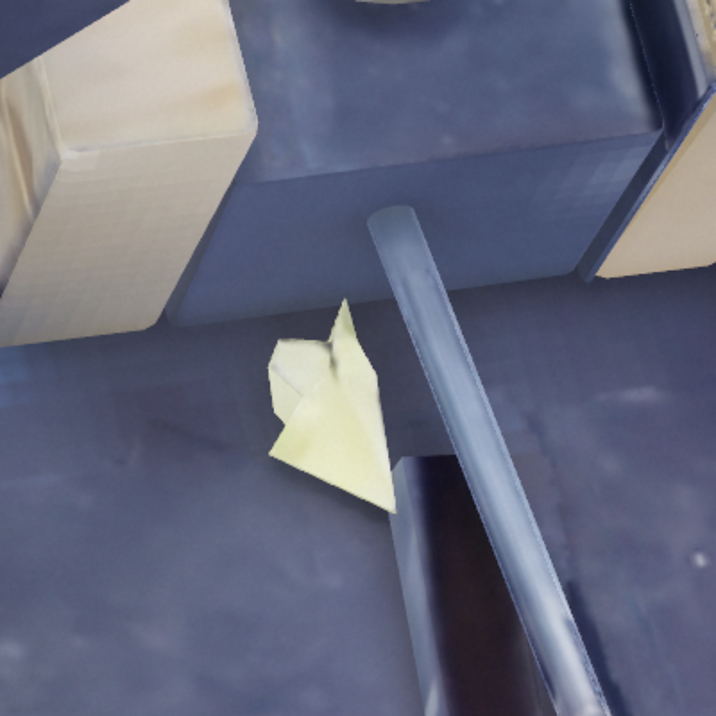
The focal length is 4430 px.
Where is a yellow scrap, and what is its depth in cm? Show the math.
Position in the image: (306, 383)
Edges: (281, 419), (381, 404)
Size in the image = sqrt((381 - 281)^2 + (419 - 404)^2) = 101 px
Real size: about 1.3 cm
Distance = focal length * real size / size in the image = 4430 * 1.3 / 101 = 57.0 cm
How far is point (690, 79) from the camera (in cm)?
52.3
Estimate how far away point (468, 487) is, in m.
0.546
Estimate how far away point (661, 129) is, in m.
0.532
